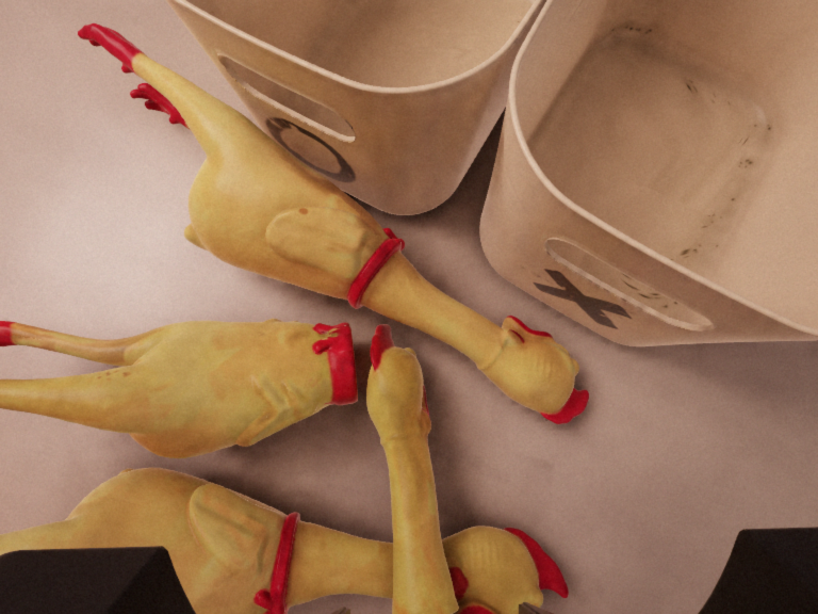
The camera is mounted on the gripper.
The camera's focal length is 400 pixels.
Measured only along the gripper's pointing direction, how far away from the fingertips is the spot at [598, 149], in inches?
8.4 inches
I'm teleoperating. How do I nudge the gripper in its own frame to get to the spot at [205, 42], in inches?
left by 4.0 inches; up by 8.0 inches; forward by 3.9 inches
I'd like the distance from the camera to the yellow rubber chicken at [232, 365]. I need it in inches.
8.4 inches
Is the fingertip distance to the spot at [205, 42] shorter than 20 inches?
yes
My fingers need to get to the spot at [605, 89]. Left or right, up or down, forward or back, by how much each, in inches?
right by 5.6 inches; up by 8.8 inches; forward by 9.2 inches
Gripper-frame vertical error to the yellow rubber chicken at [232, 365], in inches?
up by 2.0 inches
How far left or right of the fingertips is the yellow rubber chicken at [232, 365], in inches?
left by 4.0 inches
